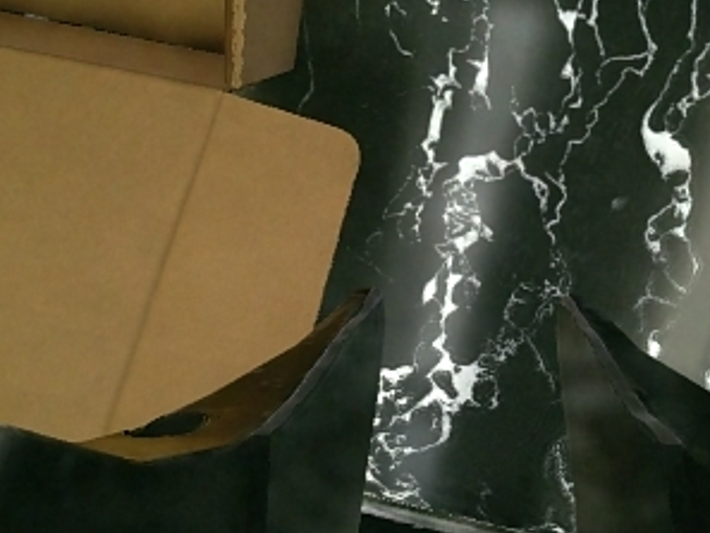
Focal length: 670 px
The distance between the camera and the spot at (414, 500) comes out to 392 millimetres.
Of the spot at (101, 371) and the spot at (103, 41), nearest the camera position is the spot at (101, 371).
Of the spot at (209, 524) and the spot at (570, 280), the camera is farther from the spot at (570, 280).
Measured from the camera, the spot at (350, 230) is 332 millimetres away.
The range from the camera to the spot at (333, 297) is 349 millimetres.
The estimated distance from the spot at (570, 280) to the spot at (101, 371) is 205 millimetres.
